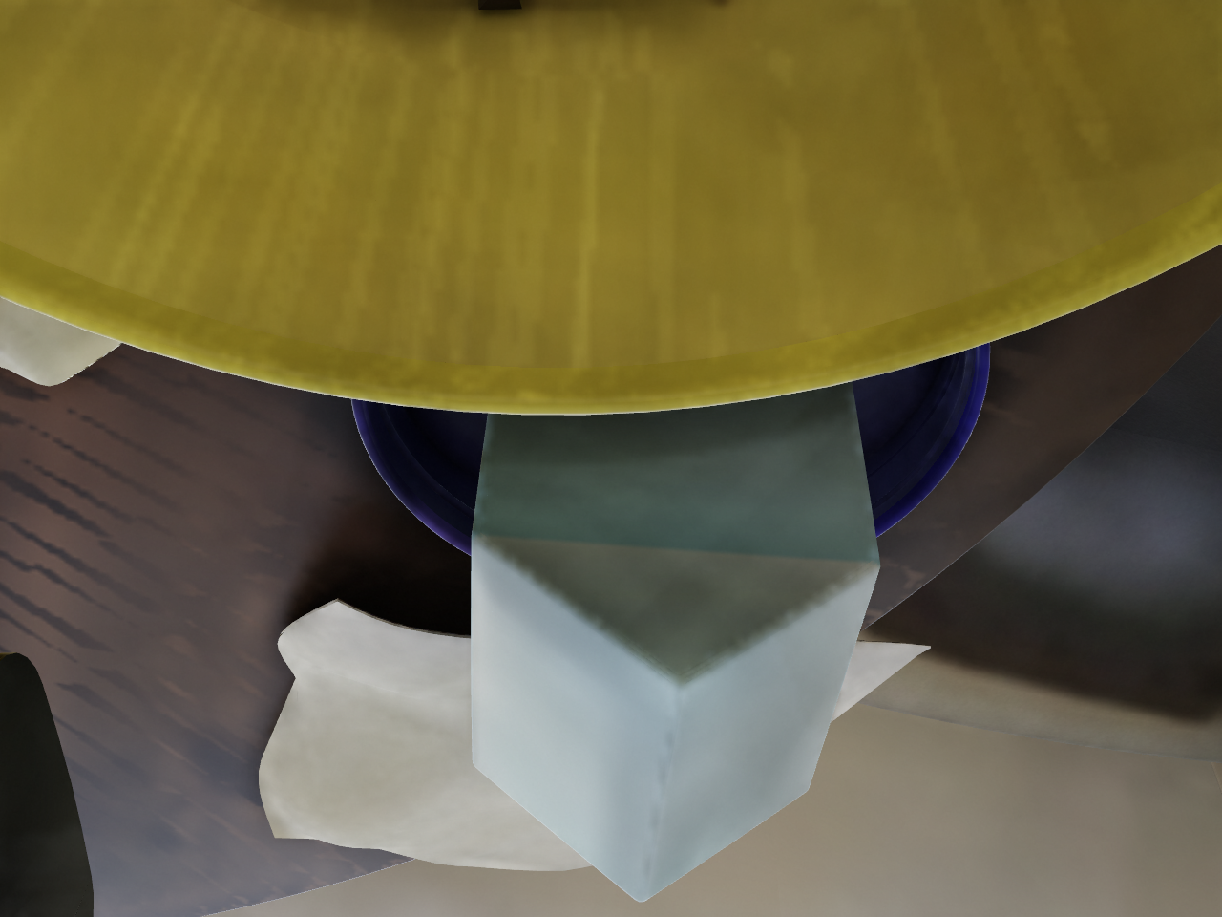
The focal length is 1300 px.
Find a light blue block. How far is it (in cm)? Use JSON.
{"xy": [684, 557], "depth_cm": 14.9}
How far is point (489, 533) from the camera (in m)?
0.150
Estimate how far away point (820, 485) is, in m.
0.159
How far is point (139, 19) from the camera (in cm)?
12.1
